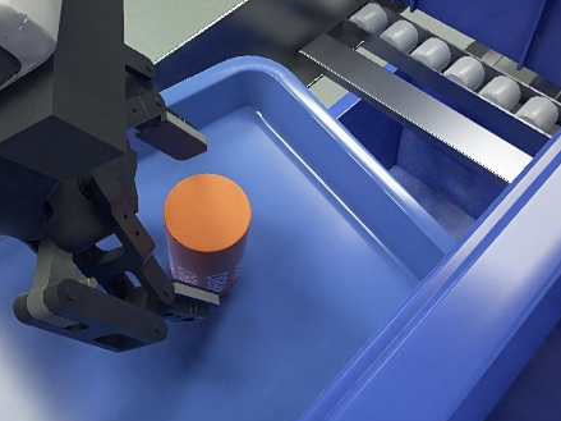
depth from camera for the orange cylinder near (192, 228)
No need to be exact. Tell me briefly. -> That's 29 centimetres.
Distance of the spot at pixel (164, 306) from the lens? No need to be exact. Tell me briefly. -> The spot at pixel (164, 306) sits about 27 centimetres away.
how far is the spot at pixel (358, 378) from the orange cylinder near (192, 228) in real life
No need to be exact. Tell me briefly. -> 17 centimetres
